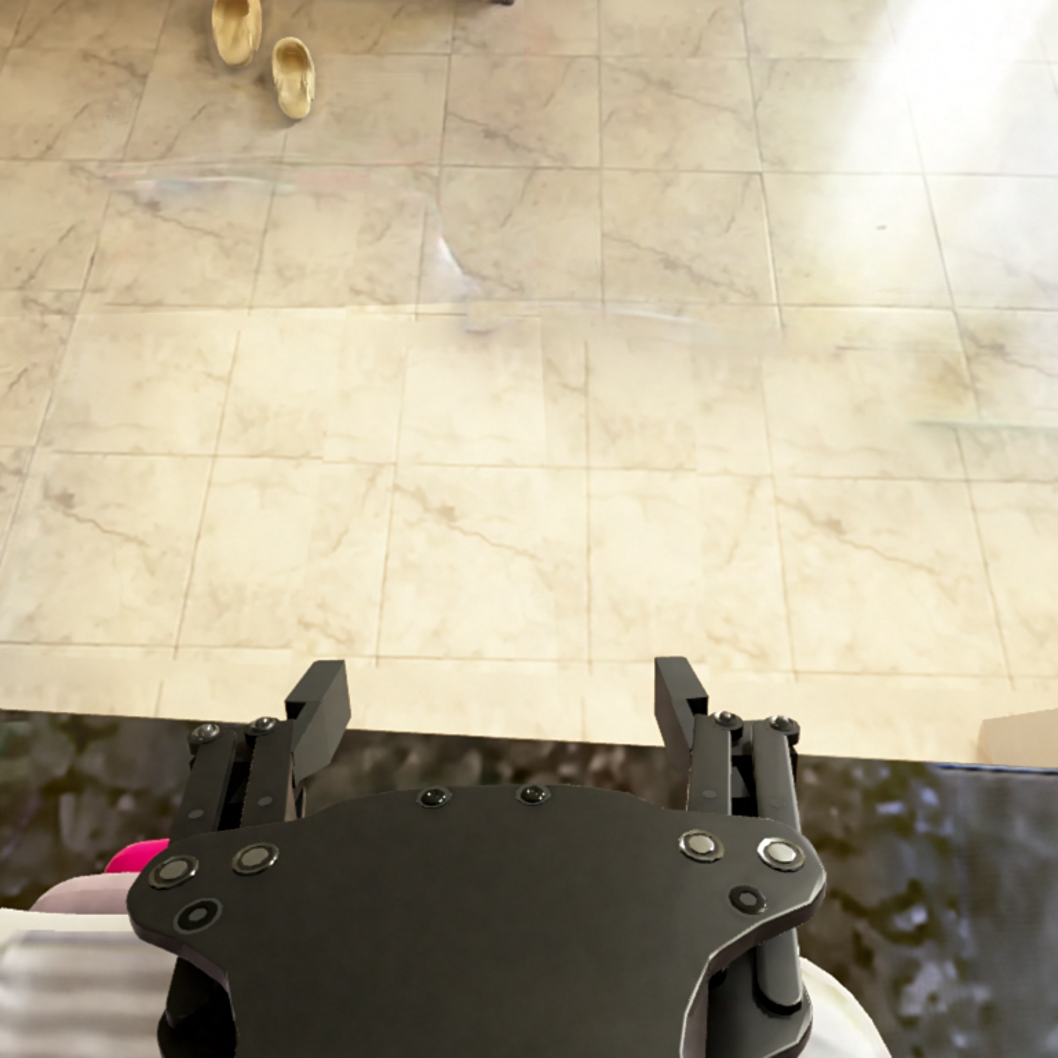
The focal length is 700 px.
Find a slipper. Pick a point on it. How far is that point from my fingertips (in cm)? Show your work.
Where the fingertips would meet: at (501, 690), depth ≈ 16.2 cm
Slipper: at (233, 30), depth ≈ 153.8 cm
Ahead = object depth − fingertip depth = 153.8 − 16.2 = 137.6 cm
Right of the fingertips ≈ -64.7 cm
Down from the fingertips ≈ -113.9 cm
Total distance = √(ahead² + right² + down²) = √(137.6² + (-64.7)² + (-113.9)²) = 190.0 cm
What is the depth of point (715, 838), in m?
0.094
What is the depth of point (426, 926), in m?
0.082
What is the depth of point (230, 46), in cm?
152.6
